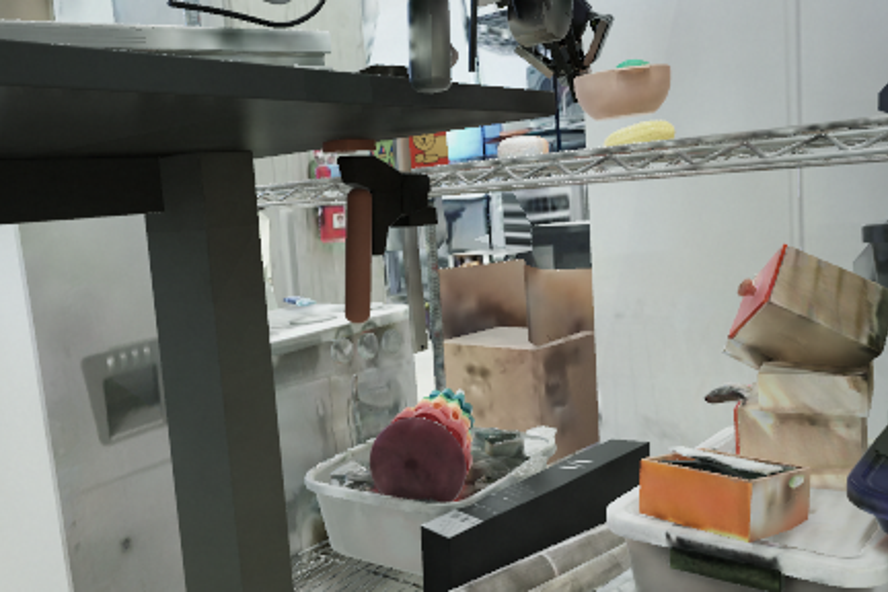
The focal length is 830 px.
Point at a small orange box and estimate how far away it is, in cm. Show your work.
Location: (660, 496)
Edges: (639, 479), (809, 510)
Size in the image = √((809 − 639)² + (510 − 479)²) = 173 px
Physical size ≈ 18.7 cm
Depth = focal length × physical size ÷ size in the image = 830 × 18.7 ÷ 173 = 89.7 cm
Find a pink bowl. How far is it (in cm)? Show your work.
Location: (607, 87)
Edges: (578, 99), (669, 86)
Size in the image = √((669 − 578)² + (99 − 86)²) = 92 px
Physical size ≈ 11.1 cm
Depth = focal length × physical size ÷ size in the image = 830 × 11.1 ÷ 92 = 100.1 cm
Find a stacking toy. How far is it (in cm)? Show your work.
Location: (422, 467)
Edges: (370, 452), (466, 464)
Size in the image = √((466 − 370)² + (464 − 452)²) = 97 px
Physical size ≈ 14.2 cm
Depth = focal length × physical size ÷ size in the image = 830 × 14.2 ÷ 97 = 121.5 cm
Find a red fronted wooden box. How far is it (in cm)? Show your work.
Location: (792, 294)
Edges: (798, 361), (827, 261)
Size in the image = √((827 − 798)² + (361 − 261)²) = 104 px
Physical size ≈ 13.0 cm
Depth = focal length × physical size ÷ size in the image = 830 × 13.0 ÷ 104 = 103.8 cm
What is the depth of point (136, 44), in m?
0.507
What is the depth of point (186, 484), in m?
0.725
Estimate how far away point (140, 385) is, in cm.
117.4
